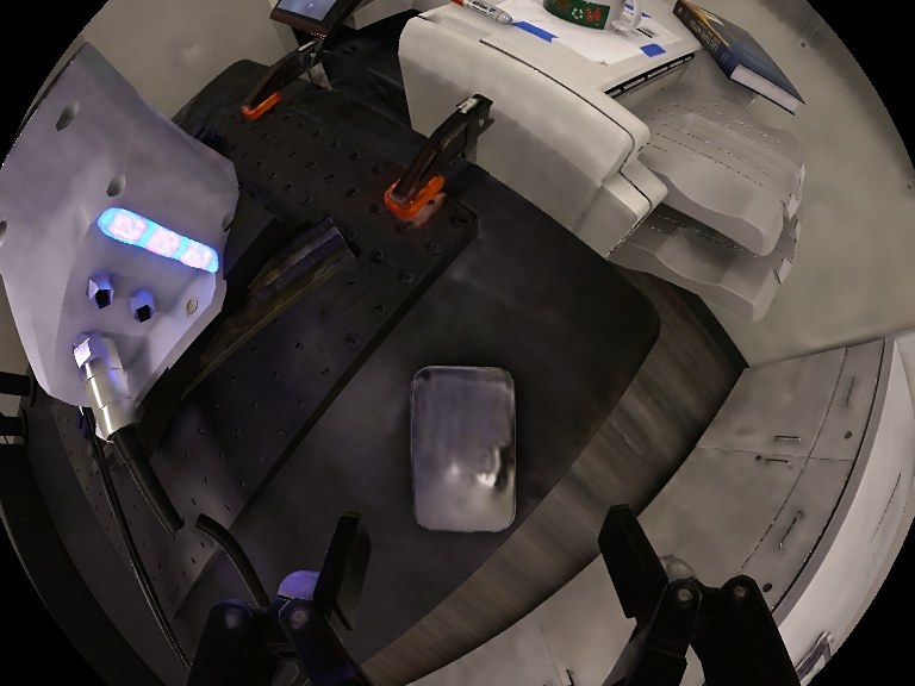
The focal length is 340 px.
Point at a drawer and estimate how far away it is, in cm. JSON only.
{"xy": [813, 474], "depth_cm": 46.4}
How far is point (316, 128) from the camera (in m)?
0.228
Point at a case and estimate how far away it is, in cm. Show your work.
Pixel: (475, 446)
Edges: (409, 448), (515, 448)
Span in pixels = 515 − 409 = 106 px
Actual span ≈ 5.8 cm
Depth = focal length × actual span / span in pixels = 340 × 5.8 / 106 = 18.6 cm
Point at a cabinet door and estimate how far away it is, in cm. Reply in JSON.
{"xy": [764, 397], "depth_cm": 87.1}
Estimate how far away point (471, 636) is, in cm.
100.7
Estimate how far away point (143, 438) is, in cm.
14.9
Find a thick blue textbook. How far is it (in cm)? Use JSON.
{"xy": [730, 76], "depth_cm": 28.7}
